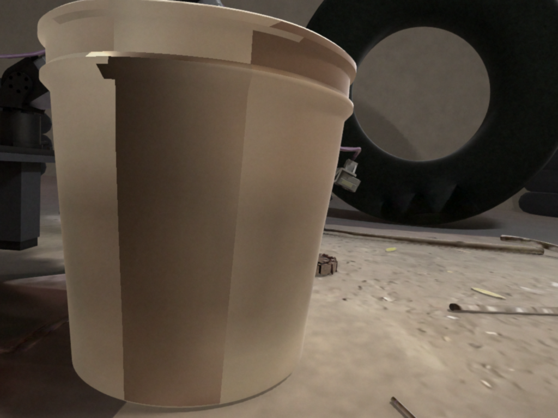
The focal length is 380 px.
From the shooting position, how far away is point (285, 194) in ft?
0.832

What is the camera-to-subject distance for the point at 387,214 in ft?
4.780

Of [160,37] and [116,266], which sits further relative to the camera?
[116,266]

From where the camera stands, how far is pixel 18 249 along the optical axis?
2.147ft

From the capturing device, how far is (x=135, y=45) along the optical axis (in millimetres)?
214

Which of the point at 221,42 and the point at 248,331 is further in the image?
the point at 248,331

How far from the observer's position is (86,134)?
23.4cm

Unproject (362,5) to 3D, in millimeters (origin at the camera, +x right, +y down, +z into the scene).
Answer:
(302, -742, 1379)

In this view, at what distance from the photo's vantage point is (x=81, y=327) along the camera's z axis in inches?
10.61

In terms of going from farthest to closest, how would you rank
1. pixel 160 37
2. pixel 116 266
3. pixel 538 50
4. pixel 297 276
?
1. pixel 538 50
2. pixel 297 276
3. pixel 116 266
4. pixel 160 37

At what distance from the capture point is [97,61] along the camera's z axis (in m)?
0.216

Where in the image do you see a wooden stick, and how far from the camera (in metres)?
(523,309), 0.511 metres

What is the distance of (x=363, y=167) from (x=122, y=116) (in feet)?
4.174

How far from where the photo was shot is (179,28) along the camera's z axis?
21.2 centimetres

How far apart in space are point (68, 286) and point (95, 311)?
4.0 centimetres

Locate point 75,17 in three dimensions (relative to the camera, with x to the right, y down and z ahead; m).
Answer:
(-0.120, -0.113, 0.223)

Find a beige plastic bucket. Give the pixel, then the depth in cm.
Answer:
[155, 91], 21.8 cm

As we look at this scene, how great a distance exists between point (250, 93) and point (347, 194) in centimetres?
127.4

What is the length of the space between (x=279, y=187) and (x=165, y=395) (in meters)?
0.159
